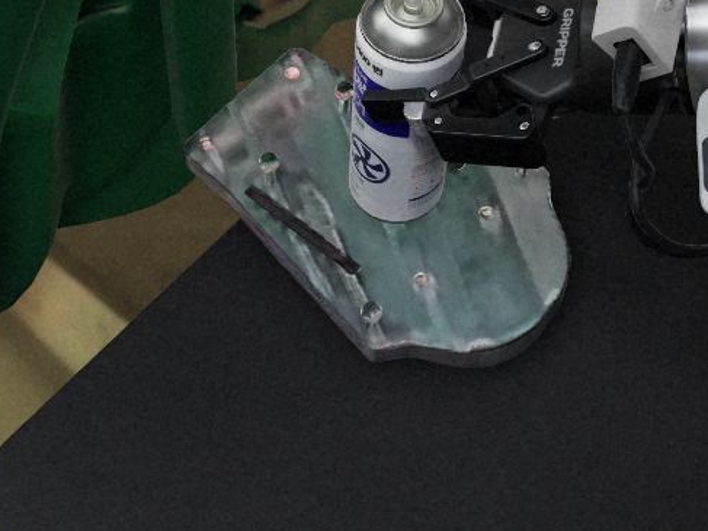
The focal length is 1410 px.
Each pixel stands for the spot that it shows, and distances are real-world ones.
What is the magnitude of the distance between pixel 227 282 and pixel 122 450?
0.14 m

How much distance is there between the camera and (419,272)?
0.95 meters

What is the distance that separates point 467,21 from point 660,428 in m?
0.30

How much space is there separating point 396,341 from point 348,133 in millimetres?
168

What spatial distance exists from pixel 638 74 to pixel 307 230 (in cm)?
37.9

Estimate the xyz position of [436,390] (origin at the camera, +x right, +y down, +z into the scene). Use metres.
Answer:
(0.053, 0.081, 0.934)

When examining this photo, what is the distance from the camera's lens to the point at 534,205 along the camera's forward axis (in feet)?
3.21

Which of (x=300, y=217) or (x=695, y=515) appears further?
(x=300, y=217)

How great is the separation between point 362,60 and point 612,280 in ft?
0.95

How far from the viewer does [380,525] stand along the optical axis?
2.910 ft

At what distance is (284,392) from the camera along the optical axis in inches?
36.67

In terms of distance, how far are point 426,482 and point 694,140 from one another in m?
0.33

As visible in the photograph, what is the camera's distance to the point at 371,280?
3.116ft

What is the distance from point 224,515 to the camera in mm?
888

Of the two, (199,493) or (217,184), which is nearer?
(199,493)

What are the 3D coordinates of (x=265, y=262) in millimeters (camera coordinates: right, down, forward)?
(-62, -2, 980)

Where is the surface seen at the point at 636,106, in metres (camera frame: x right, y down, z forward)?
(0.143, -0.081, 0.733)

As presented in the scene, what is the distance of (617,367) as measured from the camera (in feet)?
3.10

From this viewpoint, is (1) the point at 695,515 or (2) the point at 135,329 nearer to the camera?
(1) the point at 695,515

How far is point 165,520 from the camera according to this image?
886 mm

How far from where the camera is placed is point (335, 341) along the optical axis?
0.95m
